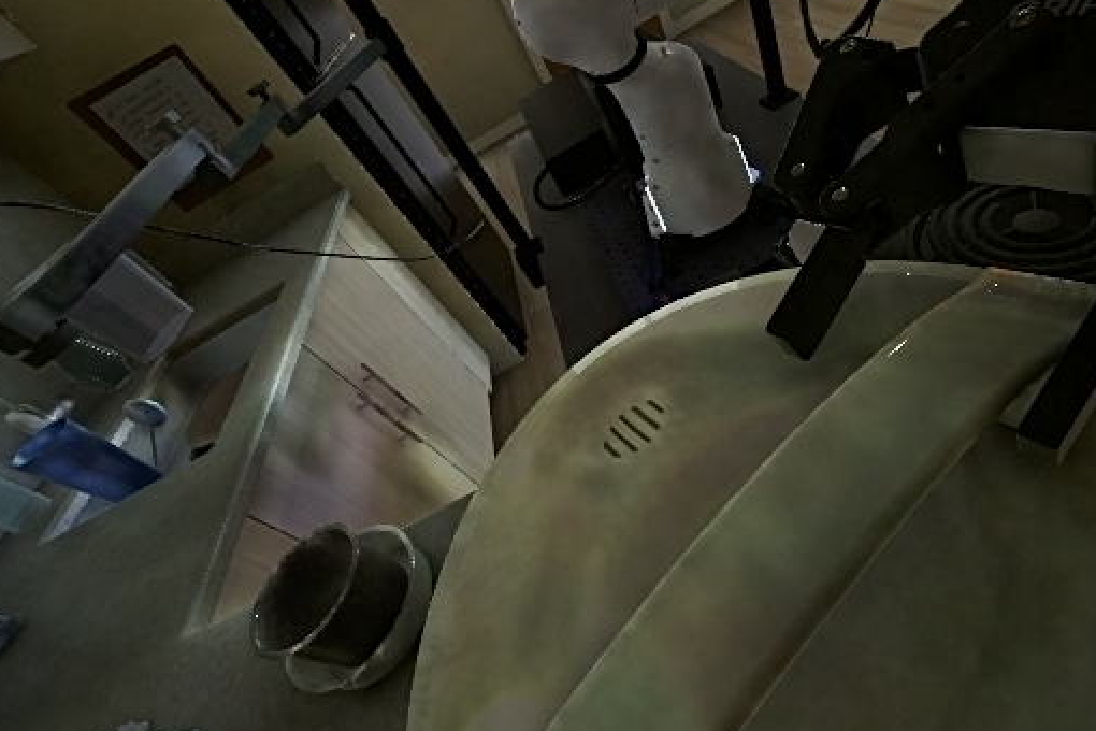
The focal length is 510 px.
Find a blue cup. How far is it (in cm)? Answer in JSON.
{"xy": [74, 452], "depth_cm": 82.9}
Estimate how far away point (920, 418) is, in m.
0.12
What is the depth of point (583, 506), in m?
0.17
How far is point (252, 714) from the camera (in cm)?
47.0
